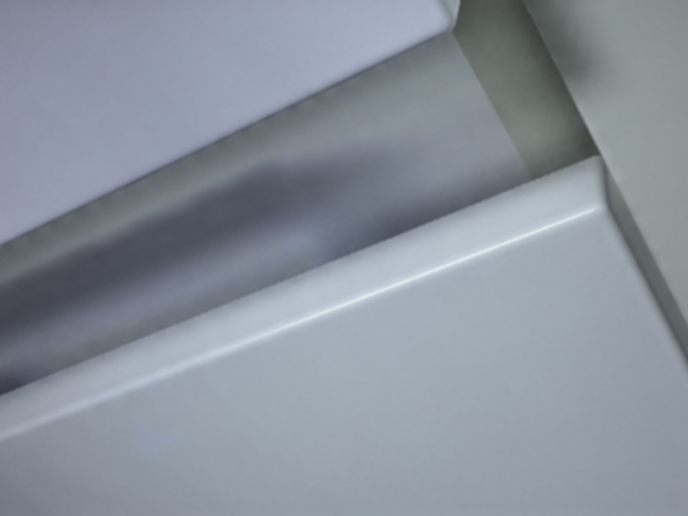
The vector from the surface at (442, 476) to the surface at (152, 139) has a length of 99 mm.
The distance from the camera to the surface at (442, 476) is 216 mm.
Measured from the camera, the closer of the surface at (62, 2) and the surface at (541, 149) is the surface at (62, 2).
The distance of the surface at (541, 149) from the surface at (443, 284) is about 31 mm.
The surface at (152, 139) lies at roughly 155 mm from the camera.
